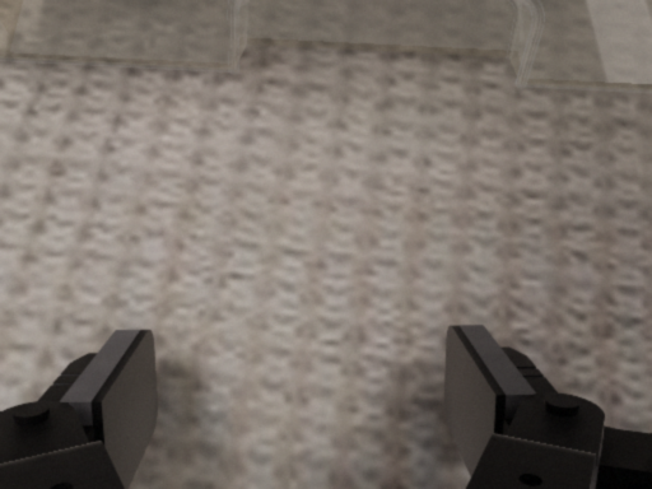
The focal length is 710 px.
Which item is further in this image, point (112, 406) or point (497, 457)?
point (112, 406)

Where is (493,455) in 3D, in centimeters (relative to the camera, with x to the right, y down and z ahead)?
(1.9, 2.5, 8.3)

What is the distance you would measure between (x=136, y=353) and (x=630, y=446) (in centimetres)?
8.6

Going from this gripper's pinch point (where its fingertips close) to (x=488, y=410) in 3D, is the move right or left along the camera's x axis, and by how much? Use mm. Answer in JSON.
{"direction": "right", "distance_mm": 32}

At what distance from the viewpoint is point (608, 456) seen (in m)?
0.102

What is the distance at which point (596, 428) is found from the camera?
0.099 m

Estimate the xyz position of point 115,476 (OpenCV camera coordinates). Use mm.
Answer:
(-23, 26, 78)

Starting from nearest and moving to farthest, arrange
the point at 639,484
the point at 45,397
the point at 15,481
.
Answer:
the point at 15,481, the point at 639,484, the point at 45,397

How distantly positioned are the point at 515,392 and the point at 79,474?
6.7 cm

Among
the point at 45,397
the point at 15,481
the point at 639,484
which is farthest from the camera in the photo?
the point at 45,397

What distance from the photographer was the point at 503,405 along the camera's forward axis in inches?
4.44

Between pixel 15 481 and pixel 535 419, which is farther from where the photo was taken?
pixel 535 419

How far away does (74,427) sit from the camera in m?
0.100

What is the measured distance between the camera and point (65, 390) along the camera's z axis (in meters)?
0.124

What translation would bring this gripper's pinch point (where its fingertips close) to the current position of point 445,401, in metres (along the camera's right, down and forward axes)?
(0.031, 0.007, 0.003)

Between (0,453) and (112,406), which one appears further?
(112,406)

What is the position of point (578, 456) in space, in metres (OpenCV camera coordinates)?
(0.029, 0.025, 0.082)

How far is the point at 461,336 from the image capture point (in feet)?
0.454

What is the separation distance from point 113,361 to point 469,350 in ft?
0.211

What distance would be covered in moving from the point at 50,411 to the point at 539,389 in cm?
8.0

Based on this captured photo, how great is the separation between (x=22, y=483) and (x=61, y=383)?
5.2cm

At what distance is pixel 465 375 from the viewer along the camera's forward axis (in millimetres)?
133

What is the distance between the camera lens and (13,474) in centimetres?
7.9

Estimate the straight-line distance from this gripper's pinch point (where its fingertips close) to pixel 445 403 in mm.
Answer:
32

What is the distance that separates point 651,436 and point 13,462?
89 millimetres

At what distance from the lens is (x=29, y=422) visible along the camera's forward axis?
0.100 m
